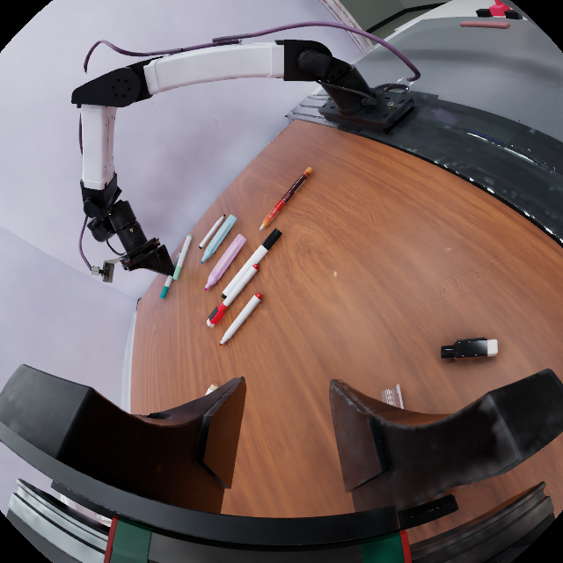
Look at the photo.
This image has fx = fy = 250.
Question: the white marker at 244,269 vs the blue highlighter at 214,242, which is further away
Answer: My answer is the blue highlighter.

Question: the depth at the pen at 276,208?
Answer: I'd estimate 14.0in.

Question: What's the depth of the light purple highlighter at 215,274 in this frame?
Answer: 15.2in from the camera.

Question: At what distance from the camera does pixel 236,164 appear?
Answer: I'd estimate 24.1in.

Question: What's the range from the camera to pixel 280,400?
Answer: Around 8.7in.

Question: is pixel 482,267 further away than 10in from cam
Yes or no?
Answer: No.

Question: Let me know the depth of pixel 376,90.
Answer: Somewhere near 14.0in.

